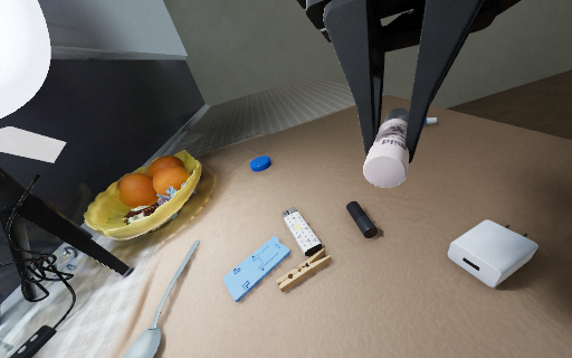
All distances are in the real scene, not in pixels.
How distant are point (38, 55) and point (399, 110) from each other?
371mm

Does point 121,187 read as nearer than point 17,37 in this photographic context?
No

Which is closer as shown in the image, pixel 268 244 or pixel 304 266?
pixel 304 266

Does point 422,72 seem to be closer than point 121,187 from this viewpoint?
Yes

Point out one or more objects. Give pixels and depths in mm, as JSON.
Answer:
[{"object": "black rectangular bar", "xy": [44, 331], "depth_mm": 231}, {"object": "white patterned lighter", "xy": [295, 220], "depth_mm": 273}, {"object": "white charger plug", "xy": [509, 250], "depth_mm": 164}, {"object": "yellow fruit bowl", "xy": [105, 205], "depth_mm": 401}, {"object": "pink lotion tube", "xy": [384, 158], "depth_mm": 91}, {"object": "blue rectangular block", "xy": [275, 251], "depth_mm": 246}]

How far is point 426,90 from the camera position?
86 mm

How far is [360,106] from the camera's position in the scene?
102mm

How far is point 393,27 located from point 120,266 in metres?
0.407

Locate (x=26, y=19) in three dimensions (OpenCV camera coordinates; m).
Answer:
(-0.277, -0.170, 0.211)

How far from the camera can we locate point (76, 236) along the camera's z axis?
0.262 metres

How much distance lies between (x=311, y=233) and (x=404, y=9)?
219 mm

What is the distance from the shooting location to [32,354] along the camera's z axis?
21.9cm

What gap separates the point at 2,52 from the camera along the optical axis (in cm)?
20.0

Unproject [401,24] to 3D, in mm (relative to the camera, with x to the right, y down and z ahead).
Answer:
(67, -90, 115)

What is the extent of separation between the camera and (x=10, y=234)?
24.0cm

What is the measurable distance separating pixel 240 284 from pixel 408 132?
0.714 feet

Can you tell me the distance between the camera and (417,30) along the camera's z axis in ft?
0.369

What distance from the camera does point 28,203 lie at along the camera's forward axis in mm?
242
